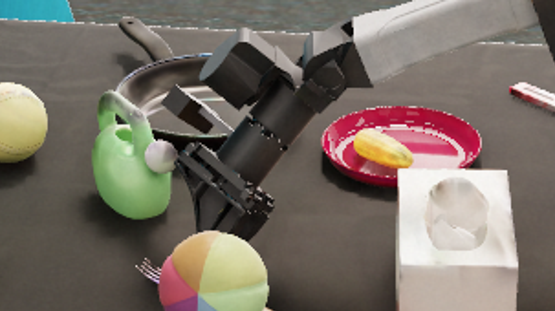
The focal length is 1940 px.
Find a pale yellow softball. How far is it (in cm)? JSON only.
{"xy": [10, 138], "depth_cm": 227.2}
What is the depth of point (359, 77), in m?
1.978
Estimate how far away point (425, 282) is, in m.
1.902
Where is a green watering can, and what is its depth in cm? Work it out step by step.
Position in the image: (138, 156)
Opposite edges: (126, 217), (139, 109)
Apparent span = sqrt((139 - 126)^2 + (217 - 109)^2) = 109 px
Physical span: about 12.5 cm
Depth = focal length * physical span / apparent span = 1940 * 12.5 / 109 = 222.5 cm
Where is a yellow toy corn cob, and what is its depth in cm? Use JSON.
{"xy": [381, 152], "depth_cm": 225.4}
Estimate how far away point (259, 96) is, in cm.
201.4
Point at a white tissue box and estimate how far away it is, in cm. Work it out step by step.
Position in the image: (478, 302)
Opposite edges: (396, 259), (517, 259)
Apparent span = 517 - 396 = 121 px
Physical span: about 11.8 cm
Depth = focal length * physical span / apparent span = 1940 * 11.8 / 121 = 189.2 cm
